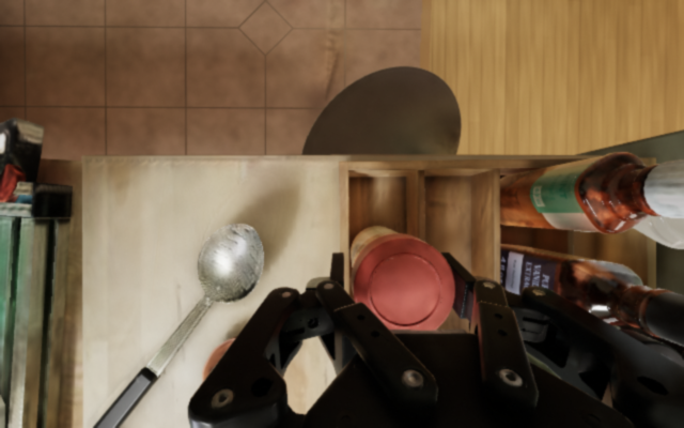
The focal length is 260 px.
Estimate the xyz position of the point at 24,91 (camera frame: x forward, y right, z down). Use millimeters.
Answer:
(1165, -1452, -559)

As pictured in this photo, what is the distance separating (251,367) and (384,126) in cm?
54.2

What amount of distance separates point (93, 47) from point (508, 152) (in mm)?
1964

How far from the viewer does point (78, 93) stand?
116.6cm

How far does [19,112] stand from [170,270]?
1.665 meters

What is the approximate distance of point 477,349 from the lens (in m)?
0.084

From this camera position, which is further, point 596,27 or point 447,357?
point 596,27

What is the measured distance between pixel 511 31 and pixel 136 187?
5.175 ft

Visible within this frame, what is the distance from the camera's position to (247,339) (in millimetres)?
85

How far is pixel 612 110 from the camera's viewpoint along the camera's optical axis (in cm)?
118.4

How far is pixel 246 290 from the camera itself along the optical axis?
0.803 feet

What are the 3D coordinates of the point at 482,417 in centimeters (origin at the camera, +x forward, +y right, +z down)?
(6.3, 3.4, 5.0)

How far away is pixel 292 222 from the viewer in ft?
0.854

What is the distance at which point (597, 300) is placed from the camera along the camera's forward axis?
14.9 cm

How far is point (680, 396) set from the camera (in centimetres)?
6.6

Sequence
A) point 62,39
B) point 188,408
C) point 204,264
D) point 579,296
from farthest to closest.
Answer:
point 62,39, point 204,264, point 579,296, point 188,408

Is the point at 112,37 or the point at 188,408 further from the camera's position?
the point at 112,37

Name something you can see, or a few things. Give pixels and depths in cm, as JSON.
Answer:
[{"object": "metal spoon", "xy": [233, 244], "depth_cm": 23.6}, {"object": "reddish-brown bottle", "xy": [620, 178], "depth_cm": 14.1}]
